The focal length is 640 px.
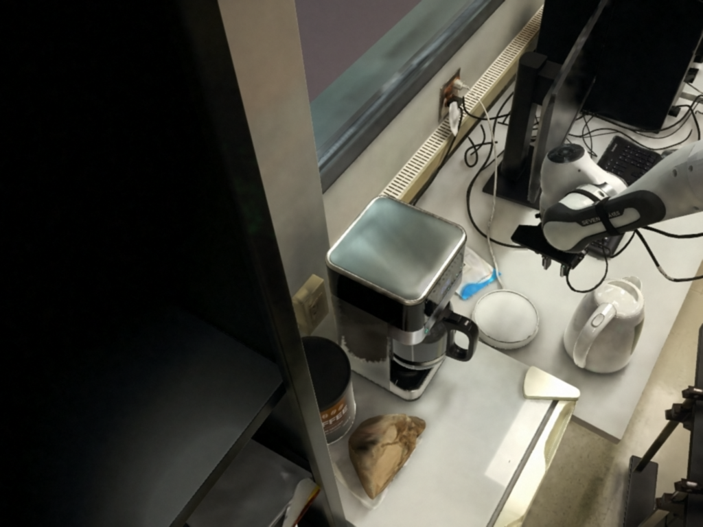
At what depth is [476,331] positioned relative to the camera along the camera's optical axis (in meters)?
1.225

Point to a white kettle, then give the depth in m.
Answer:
(588, 344), 1.360 m

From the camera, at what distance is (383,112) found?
4.981ft

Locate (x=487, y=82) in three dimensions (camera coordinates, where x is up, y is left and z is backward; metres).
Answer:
(0.561, -0.422, -1.973)

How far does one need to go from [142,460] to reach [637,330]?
3.642ft

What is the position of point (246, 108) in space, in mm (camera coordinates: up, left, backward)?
(224, 152, -919)

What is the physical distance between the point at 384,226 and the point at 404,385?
1.164 feet

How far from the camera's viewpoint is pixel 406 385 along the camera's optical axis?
4.313ft

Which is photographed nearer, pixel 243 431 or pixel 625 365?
pixel 243 431

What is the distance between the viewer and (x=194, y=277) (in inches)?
27.09

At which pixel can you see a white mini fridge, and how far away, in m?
(537, 465), 1.242 m

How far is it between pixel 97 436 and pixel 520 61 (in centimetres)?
134.9

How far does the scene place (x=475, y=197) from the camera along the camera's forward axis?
1.872 meters

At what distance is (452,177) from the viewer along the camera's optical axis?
76.05 inches

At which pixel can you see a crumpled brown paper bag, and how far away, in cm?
(376, 470), 119.3 cm

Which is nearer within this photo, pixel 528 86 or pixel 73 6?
pixel 73 6

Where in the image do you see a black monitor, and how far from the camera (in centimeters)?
[559, 90], 137.1 centimeters

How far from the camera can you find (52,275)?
2.397ft

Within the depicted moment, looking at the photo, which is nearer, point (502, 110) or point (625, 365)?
point (625, 365)

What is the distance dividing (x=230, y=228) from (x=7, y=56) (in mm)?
252

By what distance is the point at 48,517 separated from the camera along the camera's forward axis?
635 millimetres
